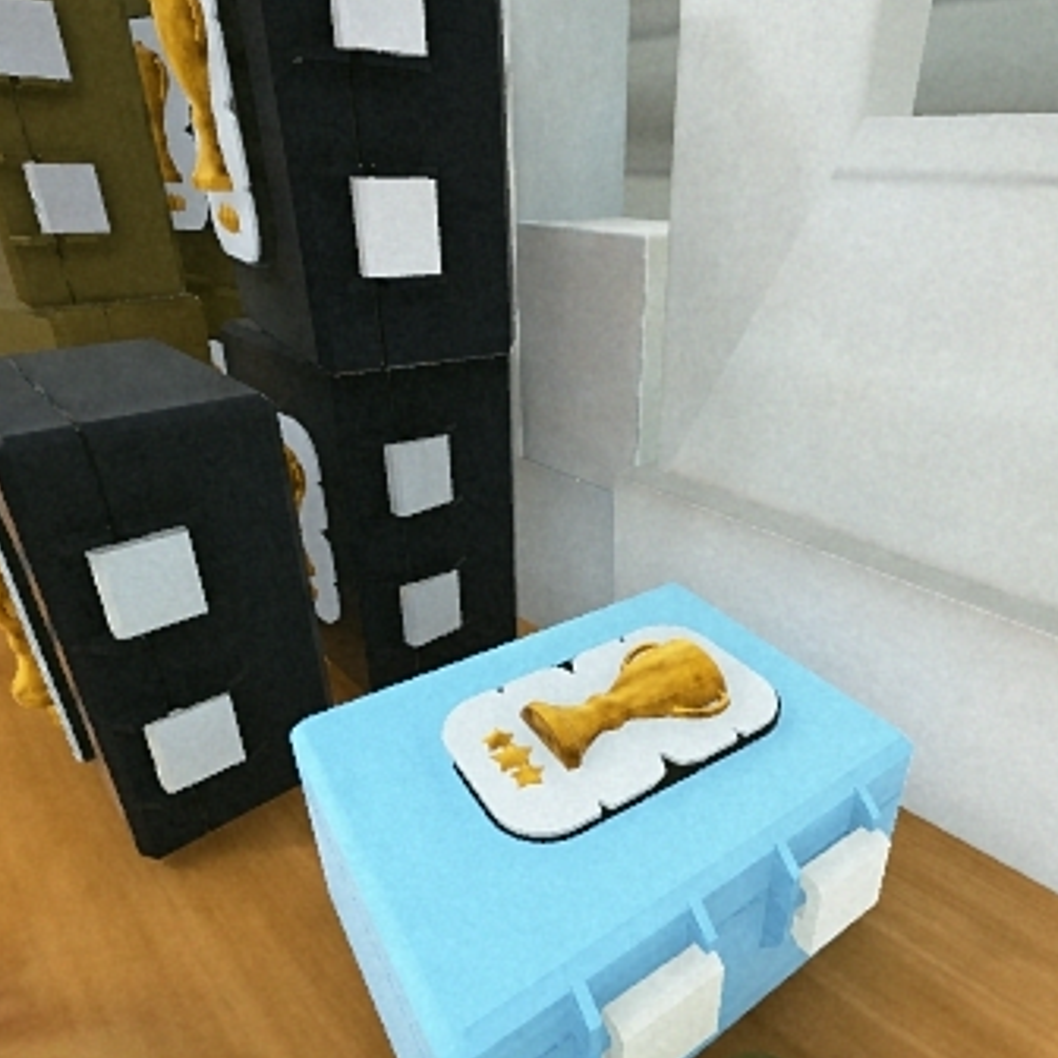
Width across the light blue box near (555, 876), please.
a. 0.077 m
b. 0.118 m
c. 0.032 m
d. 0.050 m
b.
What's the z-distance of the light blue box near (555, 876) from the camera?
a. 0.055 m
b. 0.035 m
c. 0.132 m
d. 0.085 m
c.
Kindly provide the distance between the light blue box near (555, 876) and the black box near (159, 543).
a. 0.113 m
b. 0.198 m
a.
